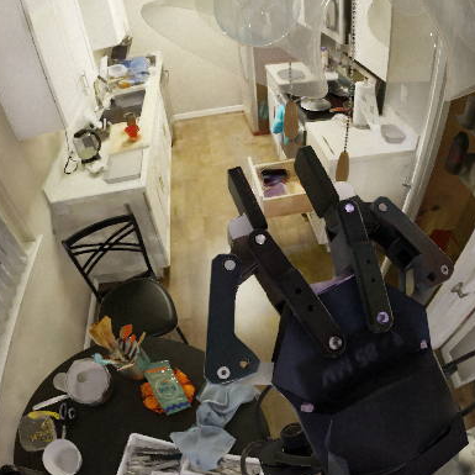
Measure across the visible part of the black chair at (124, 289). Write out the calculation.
Real size ≈ 39.6 cm
Edges: (98, 302), (156, 276)
Size in the image = √((156 − 98)² + (302 − 276)²) = 64 px
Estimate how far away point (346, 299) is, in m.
0.140
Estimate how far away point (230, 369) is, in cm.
12.7
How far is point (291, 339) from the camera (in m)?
0.135
